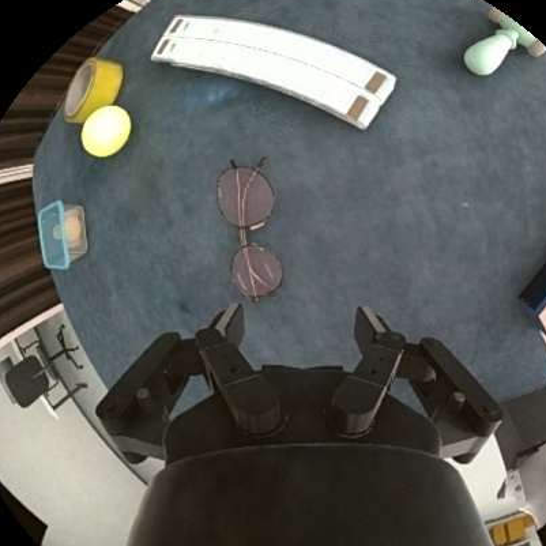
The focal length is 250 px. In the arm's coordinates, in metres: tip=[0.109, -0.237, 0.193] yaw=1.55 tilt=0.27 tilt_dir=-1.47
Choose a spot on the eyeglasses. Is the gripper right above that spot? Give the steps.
Eyeglasses: at (251, 203)
Where the gripper would land: (325, 277)
Error right in the picture ≈ -0.070 m
Error up in the picture ≈ 0.071 m
Picture right, in the arm's axes = (cos(yaw), sin(yaw)) = (cos(1.55), sin(1.55)) = (0.021, 1.000)
Picture up, in the arm's axes = (-sin(yaw), cos(yaw)) = (-1.000, 0.021)
Move = error right × picture right + error up × picture up = -0.070 × (0.021, 1.000) + 0.071 × (-1.000, 0.021) = (-0.072, -0.069) m
New position = tip + move = (0.109, -0.237) + (-0.072, -0.069) = (0.037, -0.306) m
Distance to move = √((-0.072)² + (-0.069)²) = 0.100 m
Lined up (within 0.02 m)? 0.100 ≥ 0.02, so no
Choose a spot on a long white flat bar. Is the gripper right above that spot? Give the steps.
Long white flat bar: at (354, 93)
Where the gripper would land: (325, 277)
Error right in the picture ≈ 0.020 m
Error up in the picture ≈ 0.176 m
Picture right, in the arm's axes = (cos(yaw), sin(yaw)) = (cos(1.55), sin(1.55)) = (0.021, 1.000)
Picture up, in the arm's axes = (-sin(yaw), cos(yaw)) = (-1.000, 0.021)
Move = error right × picture right + error up × picture up = 0.020 × (0.021, 1.000) + 0.176 × (-1.000, 0.021) = (-0.176, 0.024) m
New position = tip + move = (0.109, -0.237) + (-0.176, 0.024) = (-0.067, -0.213) m
Distance to move = √((-0.176)² + 0.024²) = 0.178 m
Lined up (within 0.02 m)? 0.178 ≥ 0.02, so no
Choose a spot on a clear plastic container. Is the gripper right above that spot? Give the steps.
Clear plastic container: at (76, 238)
Where the gripper would land: (325, 277)
Error right in the picture ≈ -0.433 m
Error up in the picture ≈ 0.047 m
Picture right, in the arm's axes = (cos(yaw), sin(yaw)) = (cos(1.55), sin(1.55)) = (0.021, 1.000)
Picture up, in the arm's axes = (-sin(yaw), cos(yaw)) = (-1.000, 0.021)
Move = error right × picture right + error up × picture up = -0.433 × (0.021, 1.000) + 0.047 × (-1.000, 0.021) = (-0.056, -0.432) m
New position = tip + move = (0.109, -0.237) + (-0.056, -0.432) = (0.053, -0.669) m
Distance to move = √((-0.056)² + (-0.432)²) = 0.436 m
Lined up (within 0.02 m)? 0.436 ≥ 0.02, so no
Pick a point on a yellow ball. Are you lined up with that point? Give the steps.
Yellow ball: at (102, 134)
Where the gripper would land: (325, 277)
Error right in the picture ≈ -0.272 m
Error up in the picture ≈ 0.185 m
Picture right, in the arm's axes = (cos(yaw), sin(yaw)) = (cos(1.55), sin(1.55)) = (0.021, 1.000)
Picture up, in the arm's axes = (-sin(yaw), cos(yaw)) = (-1.000, 0.021)
Move = error right × picture right + error up × picture up = -0.272 × (0.021, 1.000) + 0.185 × (-1.000, 0.021) = (-0.191, -0.268) m
New position = tip + move = (0.109, -0.237) + (-0.191, -0.268) = (-0.082, -0.505) m
Distance to move = √((-0.191)² + (-0.268)²) = 0.329 m
Lined up (within 0.02 m)? 0.329 ≥ 0.02, so no
